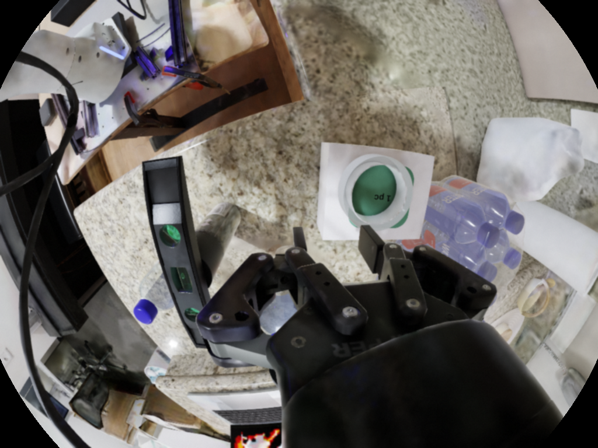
est. distance point column 148, row 208 to the spray can at column 228, row 218 - 14.9 cm.
est. distance the white plastic bag at column 510, row 150 to point column 421, row 51 - 22.6 cm.
est. distance point column 458, row 129 to point column 414, row 151 - 11.5 cm.
est. distance point column 148, row 116 to point column 333, row 75 - 72.8 cm.
range delta point column 148, row 116 minus point column 333, row 75 - 35.0 cm.
the white plastic bag at column 510, row 150 range from camera - 23.5 cm.
